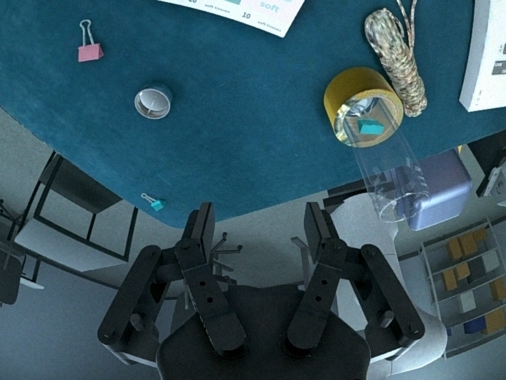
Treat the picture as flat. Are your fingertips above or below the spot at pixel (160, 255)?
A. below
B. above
B

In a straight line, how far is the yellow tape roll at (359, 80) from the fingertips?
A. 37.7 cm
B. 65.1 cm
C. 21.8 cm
C

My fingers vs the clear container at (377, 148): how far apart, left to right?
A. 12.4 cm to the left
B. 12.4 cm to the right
B

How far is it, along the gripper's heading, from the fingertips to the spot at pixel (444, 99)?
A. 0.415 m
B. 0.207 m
B

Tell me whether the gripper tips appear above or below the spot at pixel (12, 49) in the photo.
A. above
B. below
B

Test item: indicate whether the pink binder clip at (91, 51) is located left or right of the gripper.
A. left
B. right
A

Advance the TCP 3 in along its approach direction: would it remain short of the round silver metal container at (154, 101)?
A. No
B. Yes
B

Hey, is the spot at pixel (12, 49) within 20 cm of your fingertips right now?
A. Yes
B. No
B

